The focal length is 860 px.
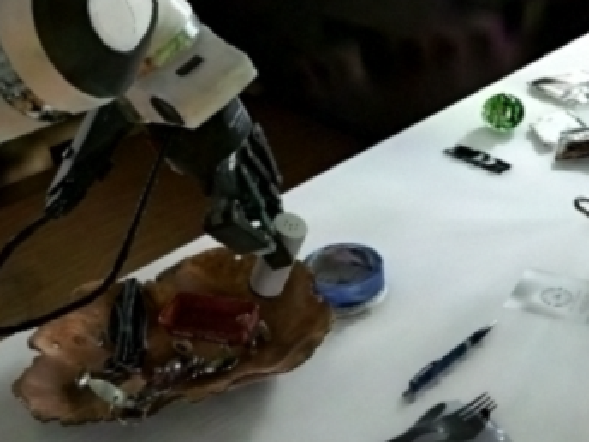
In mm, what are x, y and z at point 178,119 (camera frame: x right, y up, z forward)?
(-79, 70, 601)

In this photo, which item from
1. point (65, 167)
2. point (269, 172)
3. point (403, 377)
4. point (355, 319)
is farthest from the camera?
point (355, 319)

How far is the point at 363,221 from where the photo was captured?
1.109 metres

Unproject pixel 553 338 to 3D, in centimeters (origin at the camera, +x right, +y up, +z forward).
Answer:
(26.7, -12.1, 86.4)

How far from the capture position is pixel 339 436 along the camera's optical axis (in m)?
0.792

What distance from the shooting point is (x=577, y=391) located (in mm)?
795

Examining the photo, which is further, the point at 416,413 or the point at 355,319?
the point at 355,319

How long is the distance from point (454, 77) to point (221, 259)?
5.113 ft

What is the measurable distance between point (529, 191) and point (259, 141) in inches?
19.83

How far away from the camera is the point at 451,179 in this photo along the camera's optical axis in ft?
3.857

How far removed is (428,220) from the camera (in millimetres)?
1092

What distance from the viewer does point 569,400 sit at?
788 millimetres

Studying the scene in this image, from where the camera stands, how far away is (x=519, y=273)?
0.968 metres

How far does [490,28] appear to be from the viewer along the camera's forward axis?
7.205ft

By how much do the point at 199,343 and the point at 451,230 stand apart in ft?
1.144

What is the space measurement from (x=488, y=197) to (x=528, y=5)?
1.233m

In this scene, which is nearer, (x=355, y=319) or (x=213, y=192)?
(x=213, y=192)

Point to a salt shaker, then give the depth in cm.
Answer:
[269, 281], 77.4 cm
